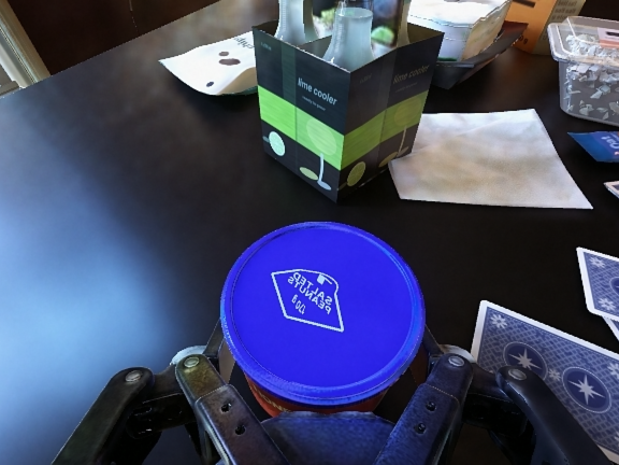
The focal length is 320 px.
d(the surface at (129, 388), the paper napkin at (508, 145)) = 37.7 cm.
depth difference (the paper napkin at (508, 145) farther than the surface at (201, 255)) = 9.2 cm.
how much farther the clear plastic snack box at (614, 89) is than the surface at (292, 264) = 20.4 cm.
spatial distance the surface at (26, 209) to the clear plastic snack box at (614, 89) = 60.2 cm.
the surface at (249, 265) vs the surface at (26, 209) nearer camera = The surface at (249, 265).
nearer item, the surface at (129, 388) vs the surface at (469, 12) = The surface at (129, 388).
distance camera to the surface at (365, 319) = 12.9 cm.
